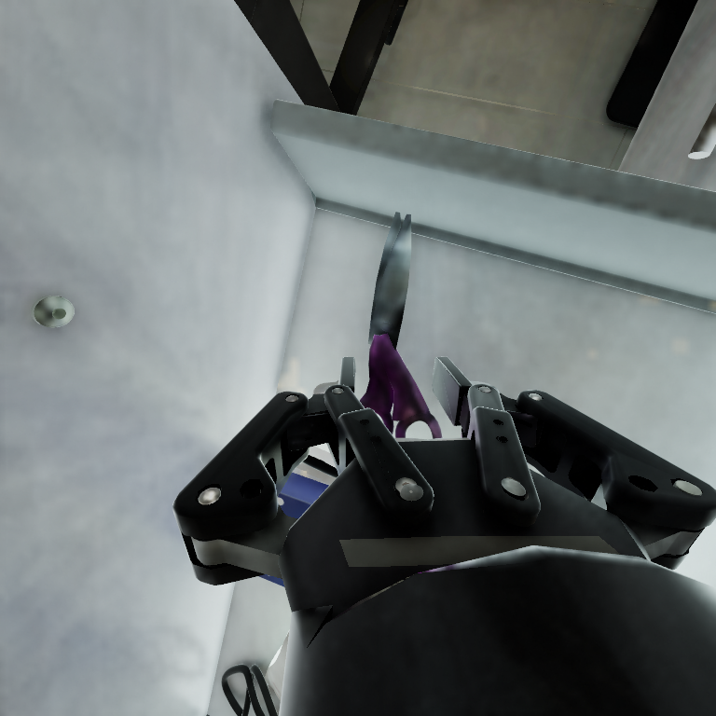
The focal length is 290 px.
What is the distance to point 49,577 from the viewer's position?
0.363 ft

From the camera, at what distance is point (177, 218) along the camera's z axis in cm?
11.2

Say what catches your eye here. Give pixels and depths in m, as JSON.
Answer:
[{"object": "purple scissors", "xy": [391, 384], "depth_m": 0.158}]

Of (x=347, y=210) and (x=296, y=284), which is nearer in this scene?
(x=347, y=210)

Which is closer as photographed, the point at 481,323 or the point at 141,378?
the point at 141,378

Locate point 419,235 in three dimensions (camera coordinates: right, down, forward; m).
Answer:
(0.042, -0.085, 0.199)

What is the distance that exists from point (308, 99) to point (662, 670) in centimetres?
71.4

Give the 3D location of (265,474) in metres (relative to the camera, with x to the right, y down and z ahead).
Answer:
(-0.025, 0.031, 0.078)

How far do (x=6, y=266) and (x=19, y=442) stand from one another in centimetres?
5.3

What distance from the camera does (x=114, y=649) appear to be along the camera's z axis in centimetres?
16.1

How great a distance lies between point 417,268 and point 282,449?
0.151 metres

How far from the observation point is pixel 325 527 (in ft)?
0.218

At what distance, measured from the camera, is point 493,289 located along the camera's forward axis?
0.196 metres

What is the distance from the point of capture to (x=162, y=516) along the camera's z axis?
16.3 cm

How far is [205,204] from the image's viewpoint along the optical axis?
0.123 metres

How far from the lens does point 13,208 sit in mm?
70

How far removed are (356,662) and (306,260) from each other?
220 mm

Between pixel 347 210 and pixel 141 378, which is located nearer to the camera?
pixel 141 378
